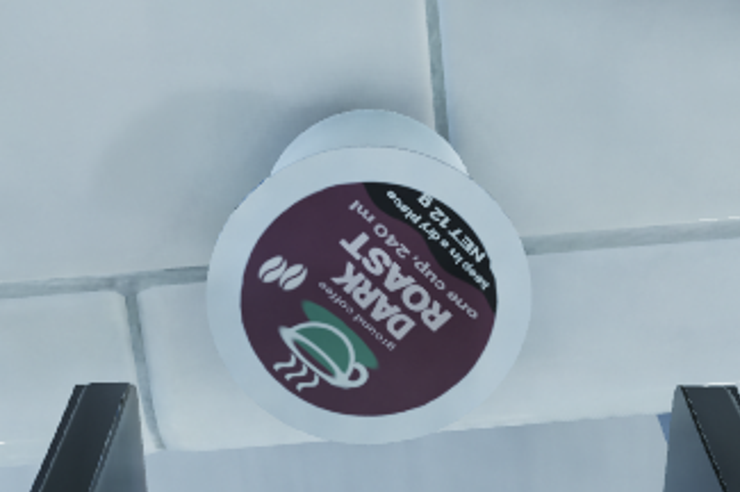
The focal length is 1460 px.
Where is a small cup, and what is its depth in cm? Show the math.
Position in the image: (374, 294)
Endpoints: (260, 182), (481, 402)
Size in pixels = sqrt((481 - 260)^2 + (402 - 182)^2) = 312 px
Physical size: about 5.0 cm
Depth = focal length * physical size / size in pixels = 1460 * 5.0 / 312 = 23.4 cm
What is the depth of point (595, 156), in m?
0.26
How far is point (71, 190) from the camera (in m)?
0.27
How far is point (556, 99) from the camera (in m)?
0.26
